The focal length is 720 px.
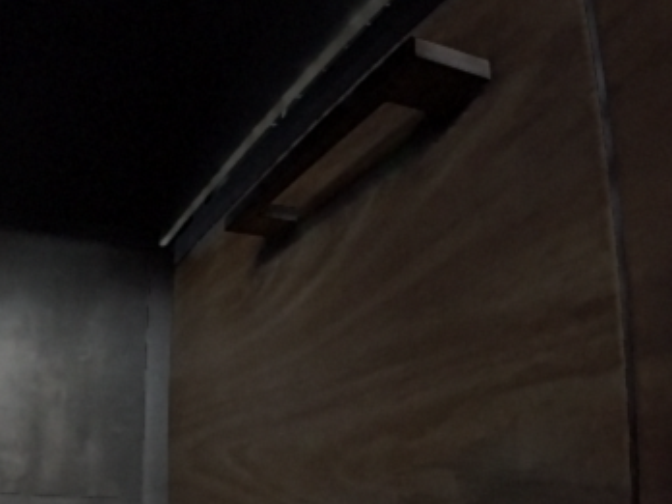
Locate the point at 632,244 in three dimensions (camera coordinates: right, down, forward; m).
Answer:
(0.082, -0.003, 0.187)

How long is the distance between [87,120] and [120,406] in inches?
13.09

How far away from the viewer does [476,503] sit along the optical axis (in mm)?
233

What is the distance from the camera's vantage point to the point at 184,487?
596 millimetres

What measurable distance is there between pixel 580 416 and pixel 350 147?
0.21 metres

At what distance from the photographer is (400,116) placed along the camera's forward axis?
1.053 feet

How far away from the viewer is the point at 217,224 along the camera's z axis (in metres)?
0.58

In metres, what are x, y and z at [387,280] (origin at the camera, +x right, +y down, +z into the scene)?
(0.022, 0.013, 0.311)

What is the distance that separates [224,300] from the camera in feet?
1.76

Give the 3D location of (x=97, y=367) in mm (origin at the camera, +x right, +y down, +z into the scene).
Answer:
(-263, 122, 751)

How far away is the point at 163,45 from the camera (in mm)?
878

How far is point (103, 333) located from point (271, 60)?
0.43 metres

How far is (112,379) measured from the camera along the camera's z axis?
2.478ft

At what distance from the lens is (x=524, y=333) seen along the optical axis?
22.4 cm

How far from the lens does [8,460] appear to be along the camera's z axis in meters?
0.68
